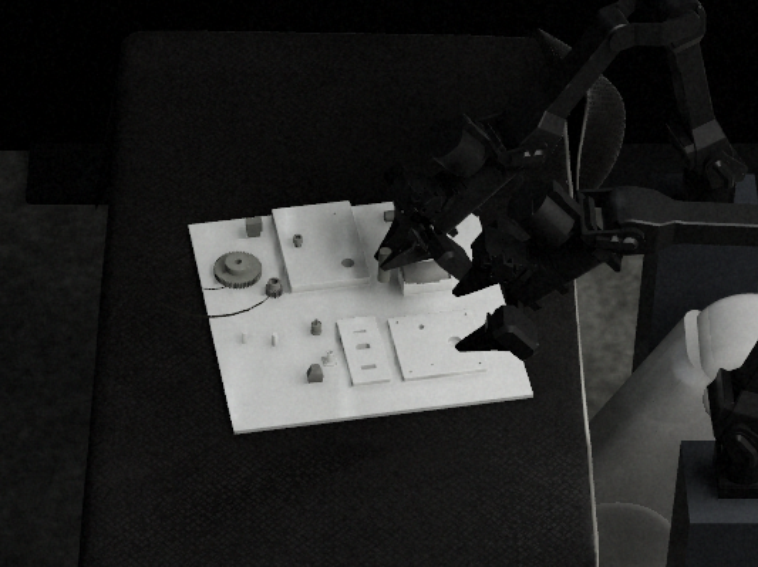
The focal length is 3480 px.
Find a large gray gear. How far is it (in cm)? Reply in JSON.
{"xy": [228, 266], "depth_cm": 452.8}
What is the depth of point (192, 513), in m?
4.250
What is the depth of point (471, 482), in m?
4.304
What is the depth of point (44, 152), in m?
5.861
